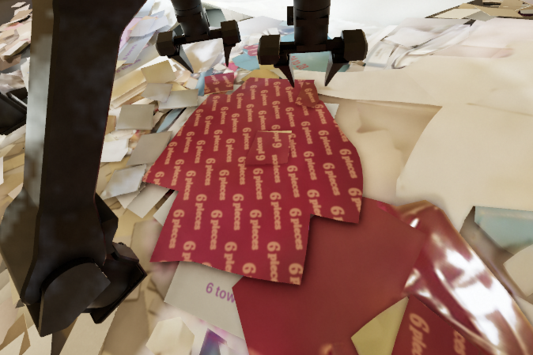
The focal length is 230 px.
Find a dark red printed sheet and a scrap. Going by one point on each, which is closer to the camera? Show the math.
Dark red printed sheet: at (217, 206), depth: about 36.7 cm
Scrap: at (376, 345), depth: about 25.5 cm
Compare the depths: 25.5 < 36.7
Closer: scrap
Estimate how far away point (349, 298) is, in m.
0.279
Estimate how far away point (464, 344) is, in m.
0.249
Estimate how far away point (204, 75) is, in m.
0.649
